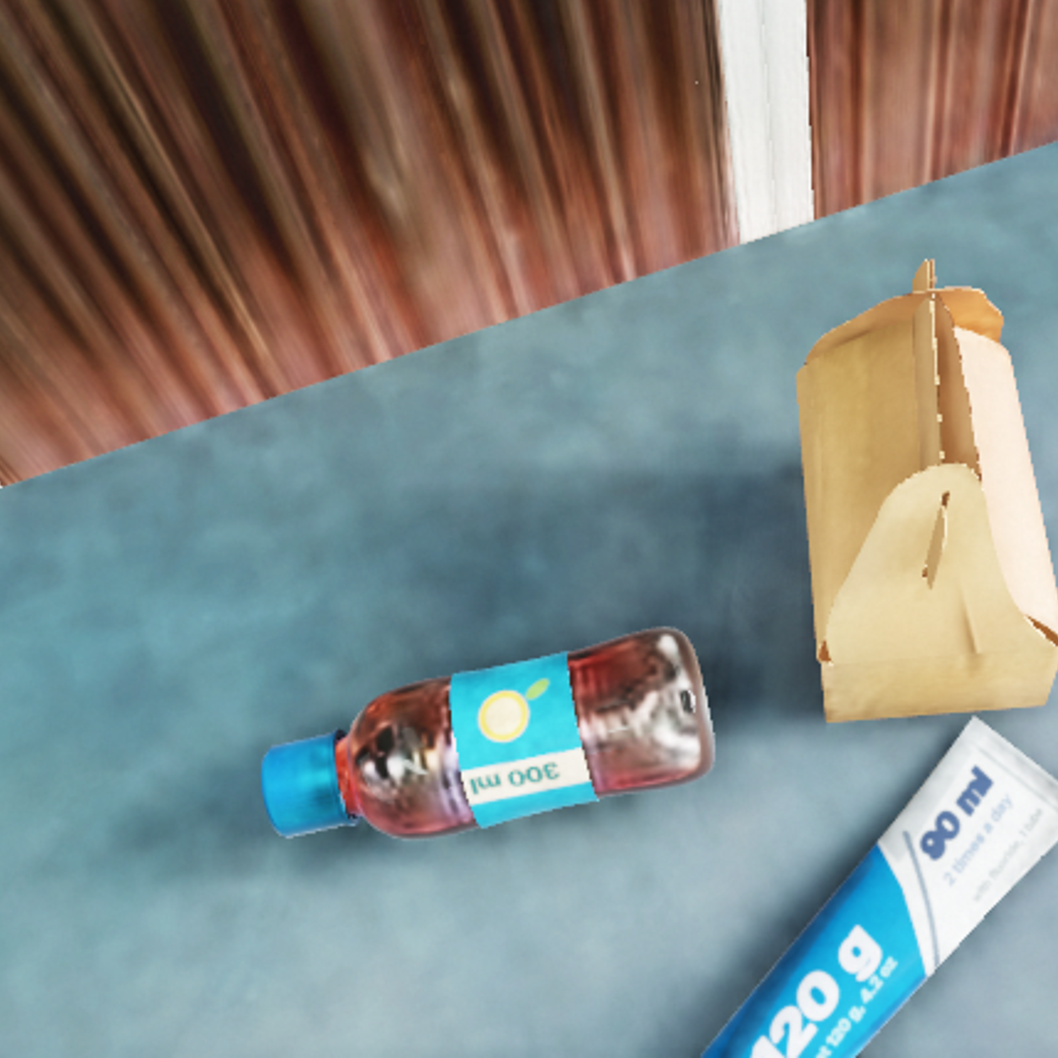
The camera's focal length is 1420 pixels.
The larger object between the cardboard gable box at 958,637 and the drink bottle at 459,765 turns out to be the cardboard gable box.
To fit around the drink bottle at 459,765, the fingers should spread 5.3 cm.
The drink bottle at 459,765 sits 48.5 cm from the camera.
The cardboard gable box at 958,637 is approximately 8.2 cm in width.
The straight-line distance between the drink bottle at 459,765 and the cardboard gable box at 958,637 is 17.5 cm.
